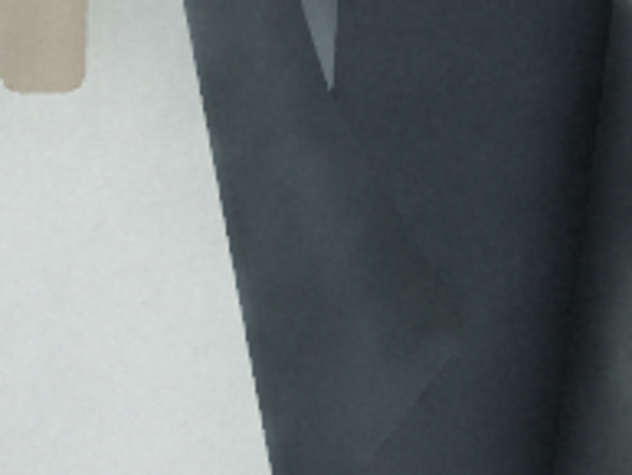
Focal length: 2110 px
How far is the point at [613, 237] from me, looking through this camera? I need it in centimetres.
5.9
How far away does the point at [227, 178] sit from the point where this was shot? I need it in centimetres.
9.0
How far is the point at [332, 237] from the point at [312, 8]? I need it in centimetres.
1.5
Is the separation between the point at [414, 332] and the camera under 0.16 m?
yep
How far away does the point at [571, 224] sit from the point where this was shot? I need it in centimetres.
6.2
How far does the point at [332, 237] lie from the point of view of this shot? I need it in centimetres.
7.6
